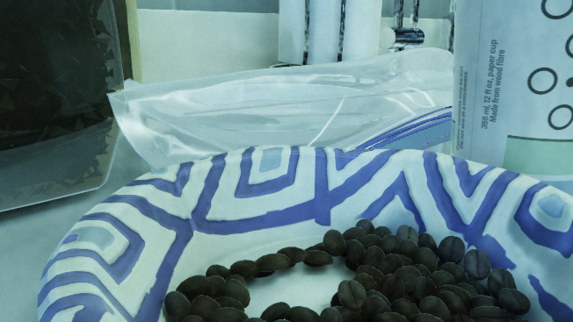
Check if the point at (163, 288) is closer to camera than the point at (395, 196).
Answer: yes
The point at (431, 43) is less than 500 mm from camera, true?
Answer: no
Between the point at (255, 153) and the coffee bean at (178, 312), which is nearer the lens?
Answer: coffee bean at (178, 312)
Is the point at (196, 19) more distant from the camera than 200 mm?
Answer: yes
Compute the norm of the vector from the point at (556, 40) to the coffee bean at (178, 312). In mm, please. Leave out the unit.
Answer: 172
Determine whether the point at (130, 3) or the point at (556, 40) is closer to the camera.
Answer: point at (556, 40)
